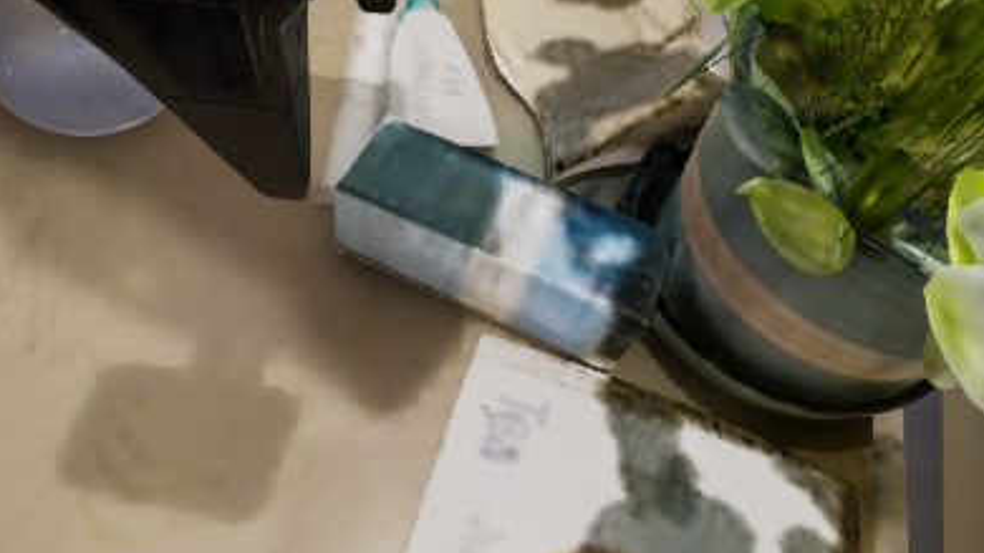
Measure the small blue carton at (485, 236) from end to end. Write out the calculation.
Actual size ≈ 12.3 cm
Endpoints: (343, 176), (655, 309)
Size in the image = √((655 − 343)² + (309 − 176)²) = 339 px
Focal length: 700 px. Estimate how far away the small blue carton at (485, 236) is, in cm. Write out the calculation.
Depth = focal length × actual size ÷ size in the image = 700 × 12.3 ÷ 339 = 25.4 cm
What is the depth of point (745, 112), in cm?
20.8
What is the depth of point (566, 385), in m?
0.275
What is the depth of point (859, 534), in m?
0.261
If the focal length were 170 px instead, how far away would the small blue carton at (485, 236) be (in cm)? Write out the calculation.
Depth = focal length × actual size ÷ size in the image = 170 × 12.3 ÷ 339 = 6.2 cm
